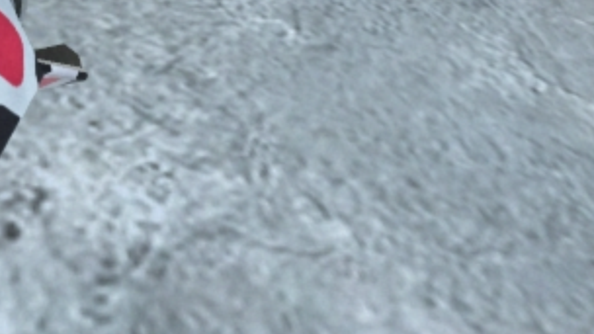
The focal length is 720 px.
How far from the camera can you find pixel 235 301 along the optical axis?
0.507 feet

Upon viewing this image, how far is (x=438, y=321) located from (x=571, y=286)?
0.039 meters

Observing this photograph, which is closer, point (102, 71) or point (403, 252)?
point (403, 252)

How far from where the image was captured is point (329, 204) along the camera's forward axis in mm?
185

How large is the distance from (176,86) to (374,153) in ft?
0.196

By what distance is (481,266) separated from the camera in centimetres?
18.1

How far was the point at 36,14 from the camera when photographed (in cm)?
22.2

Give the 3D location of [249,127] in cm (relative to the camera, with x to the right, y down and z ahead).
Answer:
(-1.4, -1.1, 20.2)

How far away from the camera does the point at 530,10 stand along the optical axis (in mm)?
303

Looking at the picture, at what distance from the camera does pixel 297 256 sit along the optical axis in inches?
6.65

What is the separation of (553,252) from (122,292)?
0.356 feet

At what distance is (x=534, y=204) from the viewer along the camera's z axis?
20.5 cm

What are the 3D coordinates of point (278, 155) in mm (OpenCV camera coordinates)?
(-5, -3, 196)

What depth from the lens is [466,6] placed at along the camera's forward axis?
29.4 centimetres

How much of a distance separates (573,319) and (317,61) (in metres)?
0.108

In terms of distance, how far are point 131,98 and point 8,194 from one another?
5.0cm

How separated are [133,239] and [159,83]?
0.207 feet

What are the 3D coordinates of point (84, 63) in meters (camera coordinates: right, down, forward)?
(-0.063, -0.031, 0.208)

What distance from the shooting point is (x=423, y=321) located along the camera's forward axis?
16.3 cm
